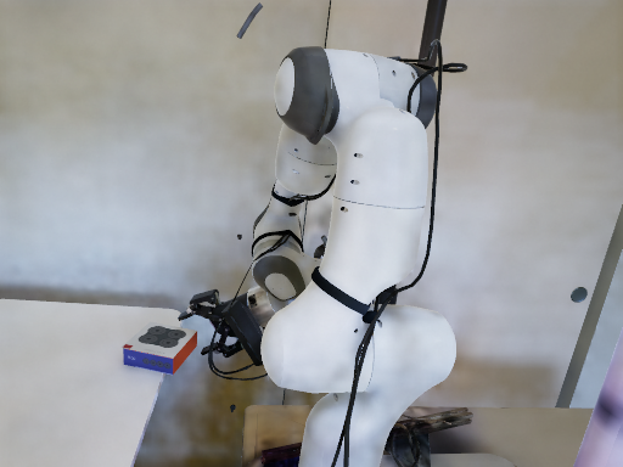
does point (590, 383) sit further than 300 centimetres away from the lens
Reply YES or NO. NO
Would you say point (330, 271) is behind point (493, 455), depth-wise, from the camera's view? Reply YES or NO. NO
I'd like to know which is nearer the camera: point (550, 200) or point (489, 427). point (489, 427)
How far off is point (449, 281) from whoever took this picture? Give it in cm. ~153.2 centimetres
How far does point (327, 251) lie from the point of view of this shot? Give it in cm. ~57.2 centimetres
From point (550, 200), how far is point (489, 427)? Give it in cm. ~75.3 centimetres
